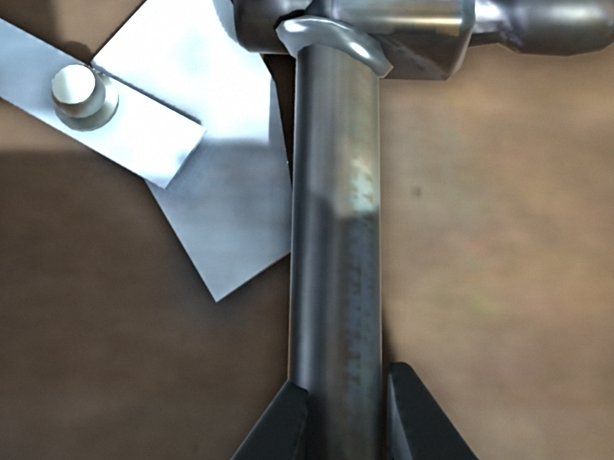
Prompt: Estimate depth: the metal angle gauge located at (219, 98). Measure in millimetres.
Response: About 135 mm.

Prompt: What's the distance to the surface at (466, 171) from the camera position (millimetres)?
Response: About 132 mm.

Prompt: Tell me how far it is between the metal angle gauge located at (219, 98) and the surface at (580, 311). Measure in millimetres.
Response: About 79 mm.

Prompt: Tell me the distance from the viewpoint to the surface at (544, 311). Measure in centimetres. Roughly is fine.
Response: About 12 cm.

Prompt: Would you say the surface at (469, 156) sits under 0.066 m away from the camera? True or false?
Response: False.

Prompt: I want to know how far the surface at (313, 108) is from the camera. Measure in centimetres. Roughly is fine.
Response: About 12 cm.

